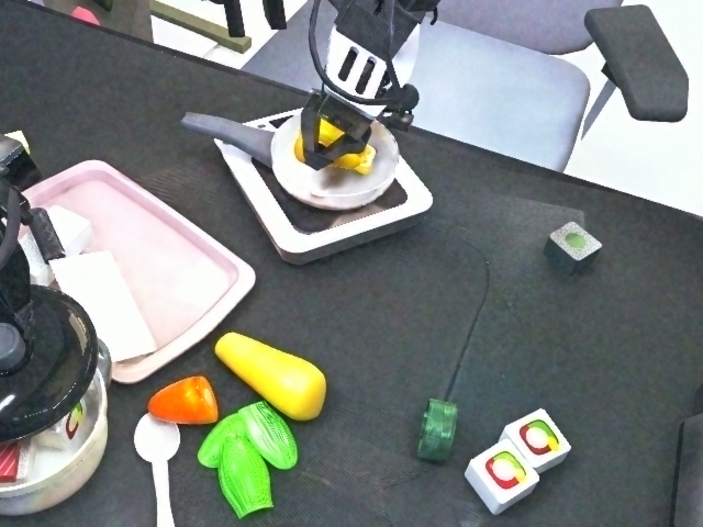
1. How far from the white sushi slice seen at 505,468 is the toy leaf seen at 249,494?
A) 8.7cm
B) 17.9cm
B)
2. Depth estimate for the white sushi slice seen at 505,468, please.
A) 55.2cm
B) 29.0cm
A)
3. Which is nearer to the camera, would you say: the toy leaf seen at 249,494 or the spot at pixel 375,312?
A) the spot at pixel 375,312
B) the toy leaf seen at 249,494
B)
